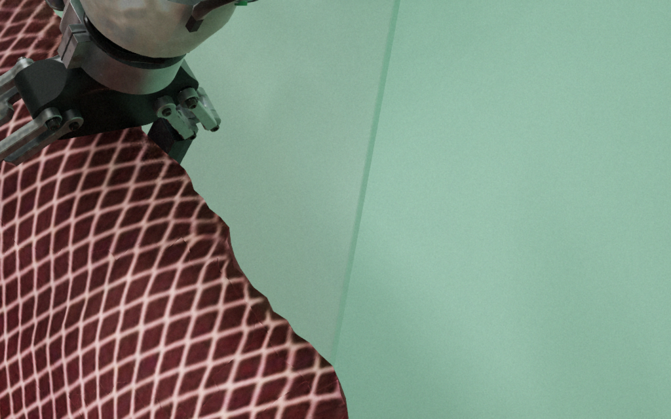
Operator: If I'm looking through this camera, how far away is the spot at pixel [58, 353]?
Robot: 31.3in
Operator: Looking at this photo, what's the depth of the spot at pixel [99, 45]?
Robot: 29.4in
Operator: At what distance from the camera does the spot at pixel [185, 103] appear?
Robot: 32.3in
Operator: does the spot at pixel [18, 68] exceed 40in in distance from the camera
Answer yes or no.
Robot: No
Operator: Could you estimate how far the spot at pixel [208, 344] is from the camera?
Robot: 29.0in
